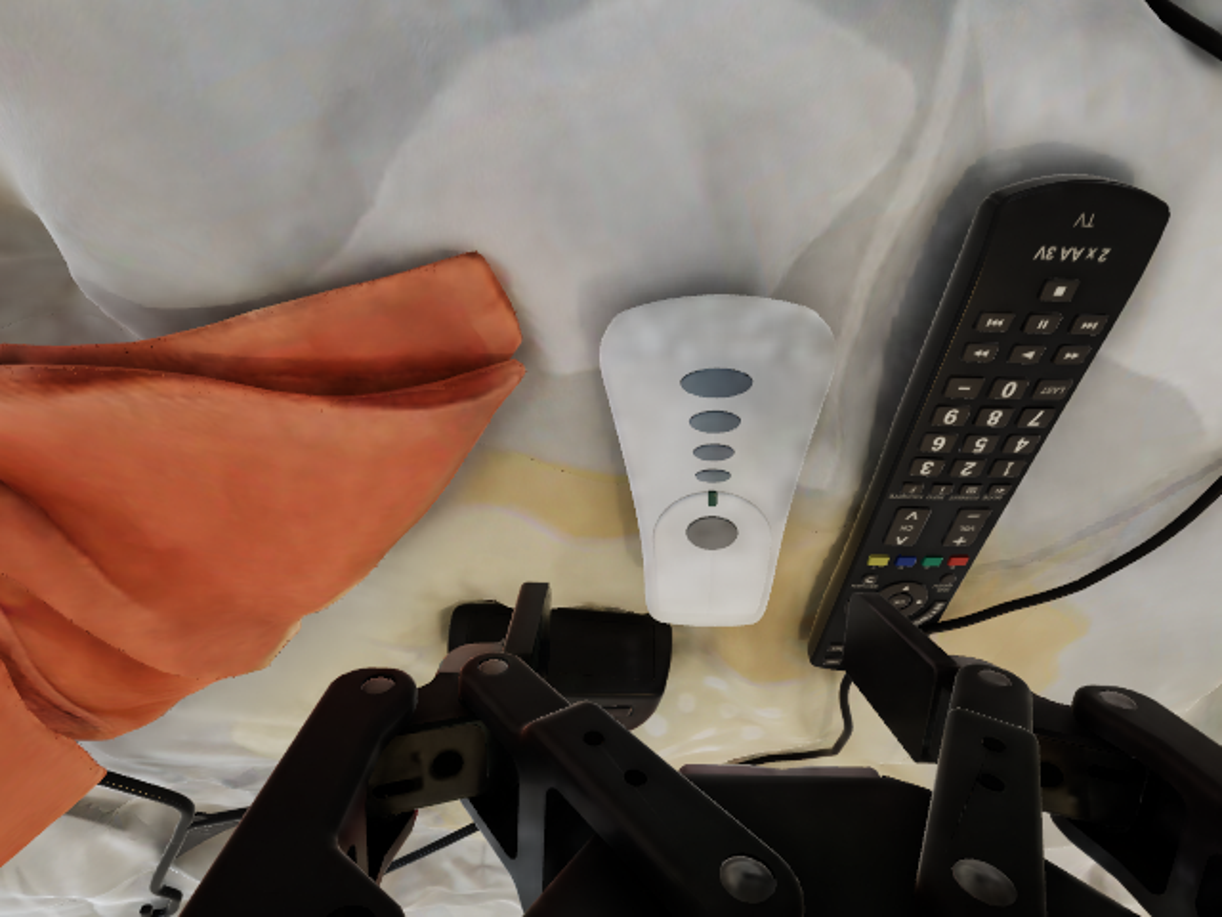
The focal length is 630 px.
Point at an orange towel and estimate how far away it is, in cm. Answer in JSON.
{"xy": [117, 572], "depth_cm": 19.6}
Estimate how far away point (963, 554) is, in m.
0.244
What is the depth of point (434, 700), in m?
0.109
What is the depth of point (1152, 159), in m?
0.174
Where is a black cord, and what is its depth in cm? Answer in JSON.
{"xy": [1135, 553], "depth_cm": 24.7}
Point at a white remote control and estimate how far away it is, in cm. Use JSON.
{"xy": [686, 381], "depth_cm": 15.8}
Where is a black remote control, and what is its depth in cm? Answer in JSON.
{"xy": [1085, 270], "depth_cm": 17.4}
